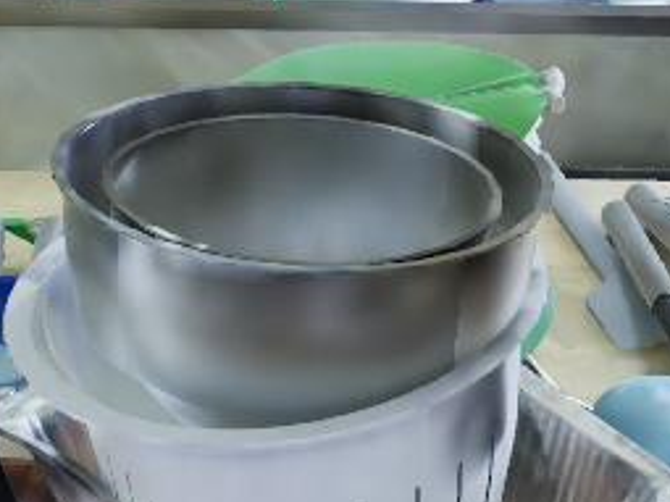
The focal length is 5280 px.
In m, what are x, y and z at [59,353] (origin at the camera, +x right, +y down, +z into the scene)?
(-0.139, 0.052, 2.669)

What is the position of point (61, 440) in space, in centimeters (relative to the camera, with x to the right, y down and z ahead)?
(-14.4, 9.9, 277.5)

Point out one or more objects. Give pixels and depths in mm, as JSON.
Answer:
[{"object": "steel bowl", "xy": [335, 243], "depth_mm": 2734}]

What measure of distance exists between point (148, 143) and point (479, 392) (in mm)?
222

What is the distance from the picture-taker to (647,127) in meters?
3.761

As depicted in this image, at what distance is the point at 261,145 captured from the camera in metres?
2.721

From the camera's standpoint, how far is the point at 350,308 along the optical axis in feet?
8.295

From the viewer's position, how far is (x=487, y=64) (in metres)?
3.061

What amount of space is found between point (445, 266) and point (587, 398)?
65.9 centimetres

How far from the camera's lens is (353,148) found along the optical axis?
2.720 m

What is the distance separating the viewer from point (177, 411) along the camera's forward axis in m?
2.613

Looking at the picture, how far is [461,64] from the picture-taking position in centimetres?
306.4

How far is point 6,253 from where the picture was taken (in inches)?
132.72
